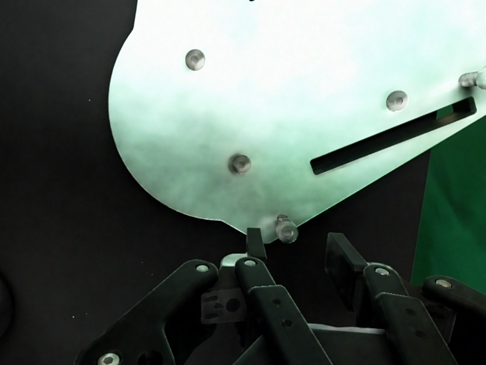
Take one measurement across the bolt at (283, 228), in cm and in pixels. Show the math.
Actual size ≈ 1.2 cm
Edge pixels: (276, 232), (295, 224)
Apparent size = √((295 − 276)² + (232 − 224)²) = 21 px
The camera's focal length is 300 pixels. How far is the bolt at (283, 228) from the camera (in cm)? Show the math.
Depth = focal length × actual size ÷ apparent size = 300 × 1.2 ÷ 21 = 17.1 cm
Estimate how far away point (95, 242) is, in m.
0.241
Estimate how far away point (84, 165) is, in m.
0.227
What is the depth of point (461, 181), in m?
0.352
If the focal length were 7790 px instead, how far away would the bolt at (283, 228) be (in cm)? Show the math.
Depth = focal length × actual size ÷ apparent size = 7790 × 1.2 ÷ 21 = 445.1 cm
